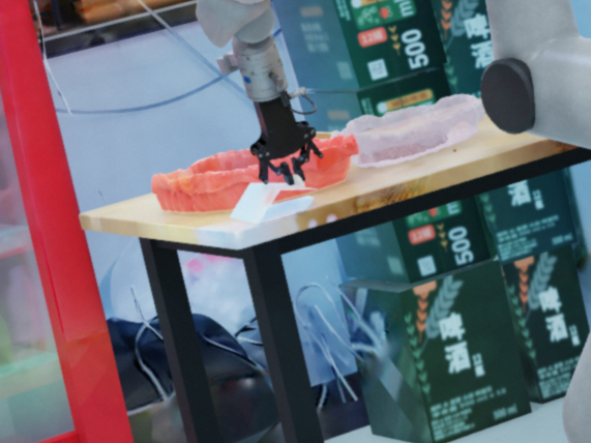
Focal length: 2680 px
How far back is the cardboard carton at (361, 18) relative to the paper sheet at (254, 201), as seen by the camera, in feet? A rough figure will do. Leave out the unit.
5
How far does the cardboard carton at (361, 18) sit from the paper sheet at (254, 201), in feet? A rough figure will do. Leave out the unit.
5
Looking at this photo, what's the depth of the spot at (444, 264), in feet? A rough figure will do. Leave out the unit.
17
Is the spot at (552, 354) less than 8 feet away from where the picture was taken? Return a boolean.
false
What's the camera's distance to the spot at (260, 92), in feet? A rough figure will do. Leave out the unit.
12
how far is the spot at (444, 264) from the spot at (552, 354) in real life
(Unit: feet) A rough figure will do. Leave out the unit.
1
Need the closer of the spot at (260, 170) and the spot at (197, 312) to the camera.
spot at (260, 170)
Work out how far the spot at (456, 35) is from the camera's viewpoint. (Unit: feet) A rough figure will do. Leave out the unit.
17
